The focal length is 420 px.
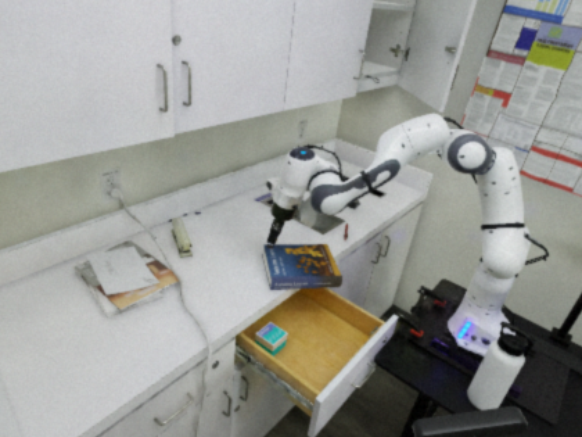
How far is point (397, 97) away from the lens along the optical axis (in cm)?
207.7

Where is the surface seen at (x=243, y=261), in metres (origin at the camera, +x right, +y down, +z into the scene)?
(-0.164, 0.150, 1.449)

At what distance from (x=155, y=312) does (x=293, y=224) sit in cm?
68.8

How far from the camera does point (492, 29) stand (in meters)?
1.72

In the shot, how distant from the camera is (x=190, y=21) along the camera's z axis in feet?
3.28

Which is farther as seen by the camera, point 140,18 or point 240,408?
point 240,408

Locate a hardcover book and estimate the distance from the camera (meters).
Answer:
(320,265), 1.407 meters

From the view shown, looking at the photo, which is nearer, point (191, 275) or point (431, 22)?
point (191, 275)

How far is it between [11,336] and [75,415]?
31.7cm

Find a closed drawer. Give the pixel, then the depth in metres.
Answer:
(162, 403), 1.059 metres

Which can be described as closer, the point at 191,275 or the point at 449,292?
the point at 191,275

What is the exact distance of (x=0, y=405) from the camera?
91.0 centimetres

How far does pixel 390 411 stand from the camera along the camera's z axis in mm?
1994

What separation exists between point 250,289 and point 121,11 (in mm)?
826

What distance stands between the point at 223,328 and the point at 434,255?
1.43m

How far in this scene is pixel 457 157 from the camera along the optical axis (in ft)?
3.47

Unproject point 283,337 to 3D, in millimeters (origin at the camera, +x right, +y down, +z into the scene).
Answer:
(-23, 374, 1306)

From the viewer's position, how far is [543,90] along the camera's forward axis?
1664 millimetres

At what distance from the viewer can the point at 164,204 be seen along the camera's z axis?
157.4 cm
